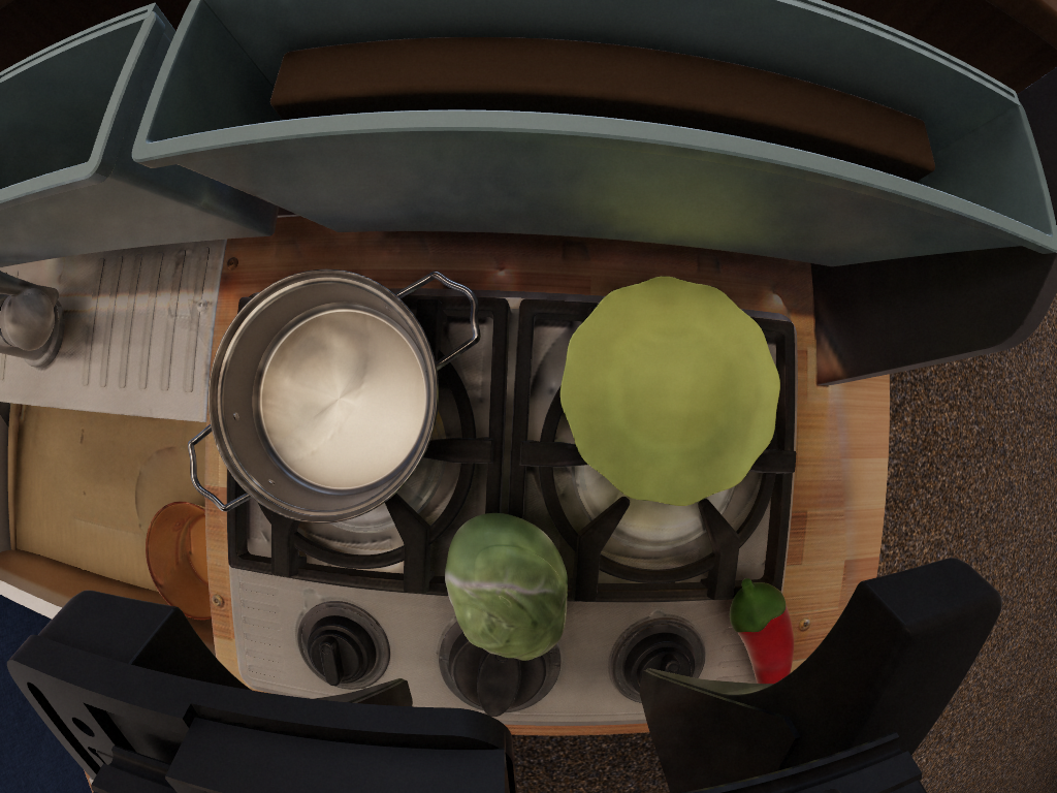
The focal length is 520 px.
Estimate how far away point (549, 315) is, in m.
0.233
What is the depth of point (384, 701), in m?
0.116
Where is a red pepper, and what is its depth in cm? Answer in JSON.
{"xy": [754, 620], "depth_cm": 19.9}
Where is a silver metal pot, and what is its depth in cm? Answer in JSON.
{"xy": [343, 406], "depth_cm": 21.5}
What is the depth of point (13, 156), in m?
0.130
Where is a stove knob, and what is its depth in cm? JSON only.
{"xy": [347, 655], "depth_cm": 21.4}
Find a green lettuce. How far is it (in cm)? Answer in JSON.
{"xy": [509, 582], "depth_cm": 18.1}
